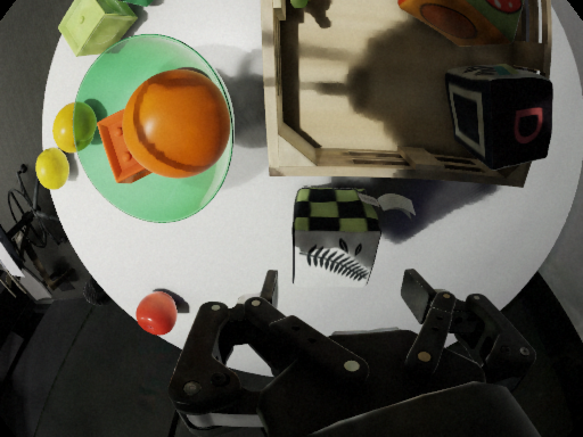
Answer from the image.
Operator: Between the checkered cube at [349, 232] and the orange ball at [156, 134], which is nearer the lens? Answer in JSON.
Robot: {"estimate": "orange ball"}
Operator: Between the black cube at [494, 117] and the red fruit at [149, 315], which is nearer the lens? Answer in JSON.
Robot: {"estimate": "black cube"}
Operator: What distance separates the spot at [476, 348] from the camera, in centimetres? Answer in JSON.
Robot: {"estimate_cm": 8.5}
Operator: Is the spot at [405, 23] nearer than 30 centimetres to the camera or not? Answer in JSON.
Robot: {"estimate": true}
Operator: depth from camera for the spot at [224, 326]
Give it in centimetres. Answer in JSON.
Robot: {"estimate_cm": 10.1}
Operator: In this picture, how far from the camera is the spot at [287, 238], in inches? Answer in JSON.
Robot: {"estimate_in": 11.9}
